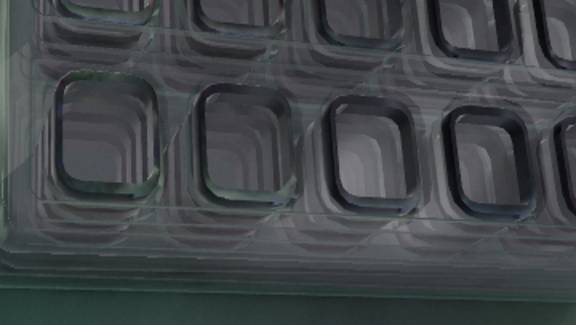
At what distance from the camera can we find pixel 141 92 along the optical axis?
0.421 metres

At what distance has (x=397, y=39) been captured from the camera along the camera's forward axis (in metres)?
0.467

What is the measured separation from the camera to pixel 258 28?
1.460 ft

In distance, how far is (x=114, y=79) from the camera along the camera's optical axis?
16.32 inches

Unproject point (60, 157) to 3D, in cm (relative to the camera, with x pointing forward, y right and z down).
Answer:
(39.6, -8.4, -0.2)

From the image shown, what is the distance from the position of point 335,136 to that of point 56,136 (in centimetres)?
11.2

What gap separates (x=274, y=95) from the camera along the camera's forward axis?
43.6 centimetres

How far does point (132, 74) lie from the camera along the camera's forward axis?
16.45 inches

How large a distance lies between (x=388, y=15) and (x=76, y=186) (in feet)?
0.551

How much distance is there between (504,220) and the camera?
1.505ft

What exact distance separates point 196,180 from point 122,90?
0.149ft

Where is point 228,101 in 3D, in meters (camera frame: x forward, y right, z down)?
(0.437, -0.024, -0.025)

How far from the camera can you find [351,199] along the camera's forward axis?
1.415 ft

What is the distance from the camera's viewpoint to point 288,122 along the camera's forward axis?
0.434 metres

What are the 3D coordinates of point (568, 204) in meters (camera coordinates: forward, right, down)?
(0.469, 0.122, 0.018)
